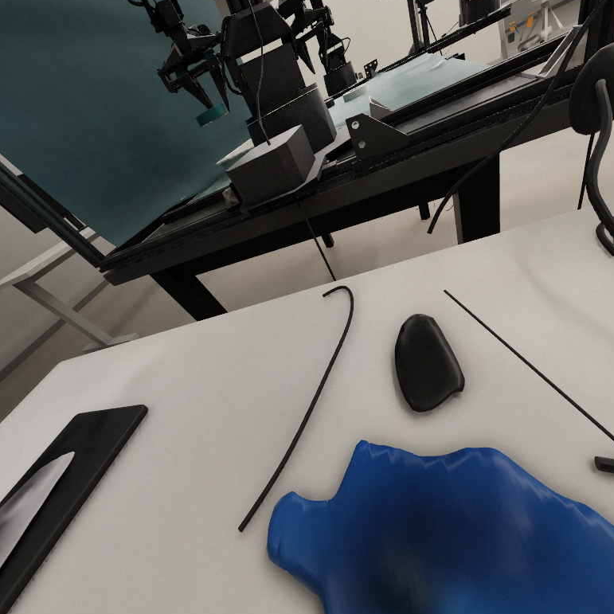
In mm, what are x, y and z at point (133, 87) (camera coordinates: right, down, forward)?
(-418, -544, 622)

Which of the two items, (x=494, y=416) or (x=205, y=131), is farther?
(x=205, y=131)

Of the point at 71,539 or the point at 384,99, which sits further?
the point at 384,99

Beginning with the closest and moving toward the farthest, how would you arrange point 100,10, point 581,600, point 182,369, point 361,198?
1. point 581,600
2. point 182,369
3. point 361,198
4. point 100,10

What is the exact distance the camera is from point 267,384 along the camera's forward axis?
0.561 feet

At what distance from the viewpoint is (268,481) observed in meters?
0.13

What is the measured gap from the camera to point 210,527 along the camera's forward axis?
0.424 feet

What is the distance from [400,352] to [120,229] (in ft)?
1.97

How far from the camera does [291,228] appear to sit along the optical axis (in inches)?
17.49

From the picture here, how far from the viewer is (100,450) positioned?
0.19m

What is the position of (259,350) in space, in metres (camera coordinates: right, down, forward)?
(-0.032, 0.029, 0.196)

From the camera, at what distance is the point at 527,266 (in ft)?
0.47

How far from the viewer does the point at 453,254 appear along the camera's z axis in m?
0.17

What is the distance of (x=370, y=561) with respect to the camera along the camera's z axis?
92 millimetres

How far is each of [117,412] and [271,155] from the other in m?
0.27

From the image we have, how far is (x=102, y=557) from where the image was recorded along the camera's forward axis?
0.473 feet

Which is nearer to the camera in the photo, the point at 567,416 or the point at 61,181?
the point at 567,416

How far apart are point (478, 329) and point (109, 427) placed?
24.8 centimetres

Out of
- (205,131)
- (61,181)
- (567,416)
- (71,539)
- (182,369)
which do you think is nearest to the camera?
(567,416)

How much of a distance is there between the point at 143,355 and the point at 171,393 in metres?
0.08

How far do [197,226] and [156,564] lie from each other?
385 millimetres

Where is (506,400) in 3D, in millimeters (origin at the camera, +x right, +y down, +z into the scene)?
(83, 37, 107)

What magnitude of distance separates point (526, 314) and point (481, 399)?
51 mm
